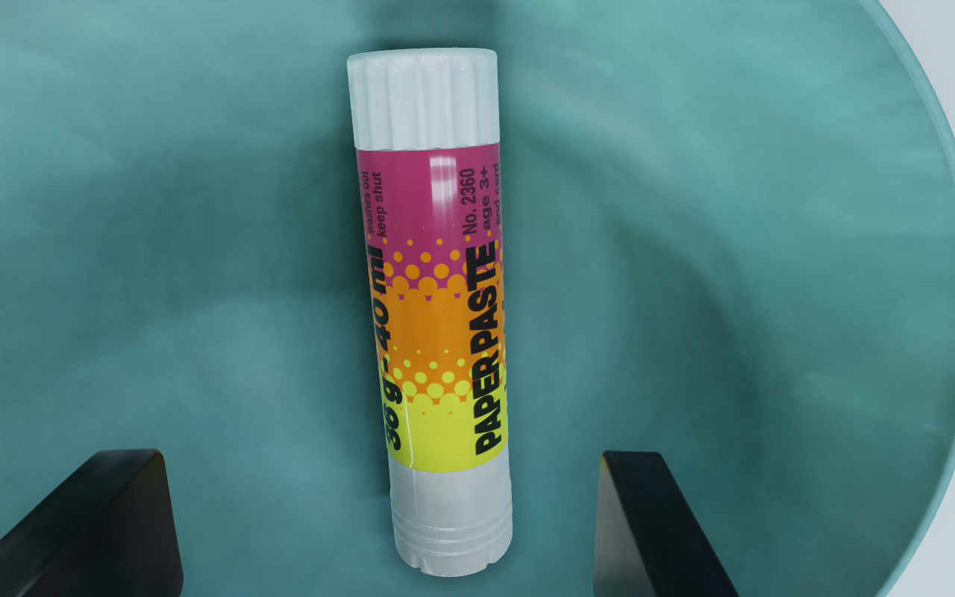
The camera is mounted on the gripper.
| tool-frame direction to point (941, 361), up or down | Up. |
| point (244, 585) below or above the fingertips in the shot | Below. |
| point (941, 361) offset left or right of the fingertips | 8.6 cm right. |
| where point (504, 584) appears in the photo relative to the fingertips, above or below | Below. |
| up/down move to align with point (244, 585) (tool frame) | 6.0 cm down. |
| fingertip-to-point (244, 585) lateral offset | 4.4 cm left. |
